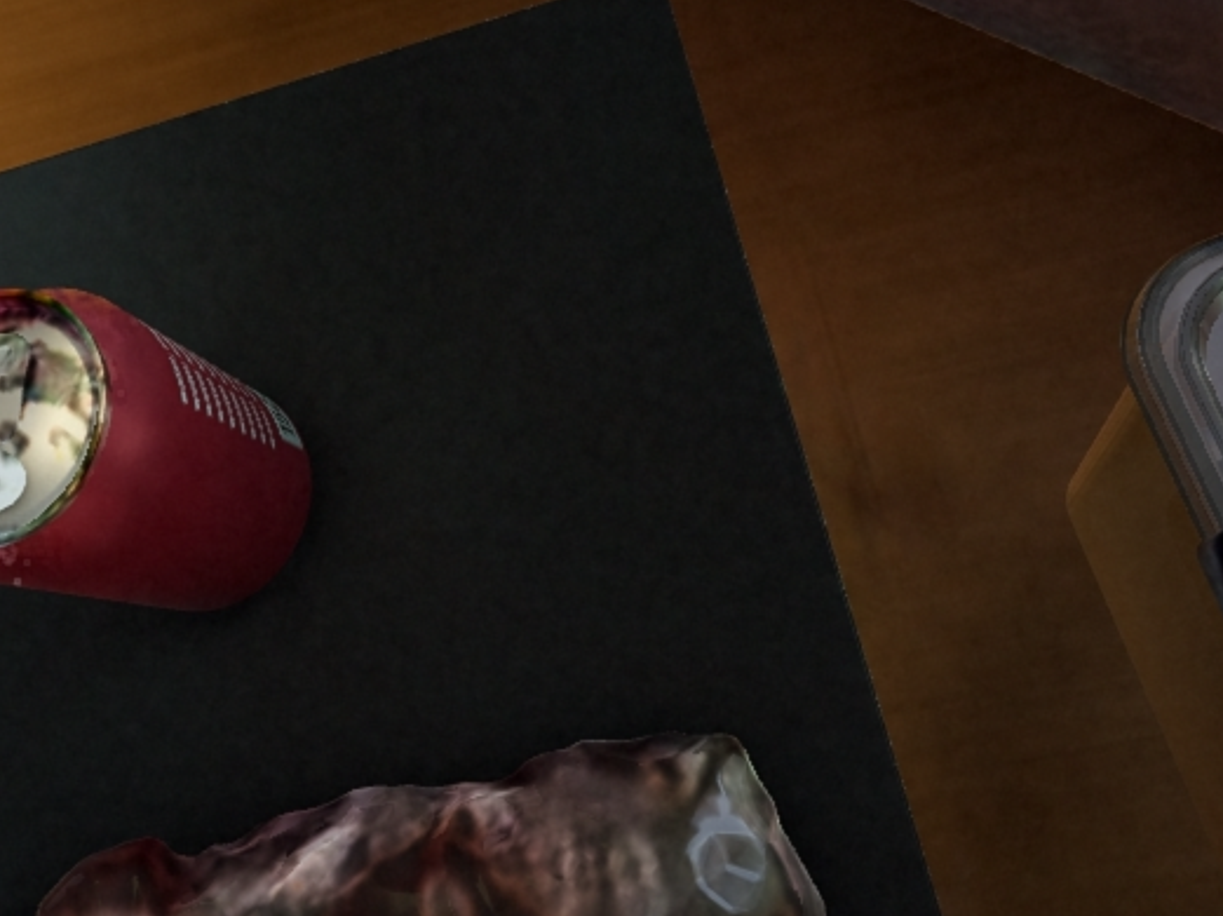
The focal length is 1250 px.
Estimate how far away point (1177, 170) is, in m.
0.810
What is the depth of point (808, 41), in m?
0.884
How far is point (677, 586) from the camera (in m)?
0.348
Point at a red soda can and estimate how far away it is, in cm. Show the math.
Position in the image: (120, 419)
Endpoints: (72, 594), (115, 305)
Size in the image = √((115 - 72)² + (594 - 305)²) = 292 px
True size ≈ 6.7 cm
Depth = focal length · true size / size in the image = 1250 · 6.7 / 292 = 28.7 cm
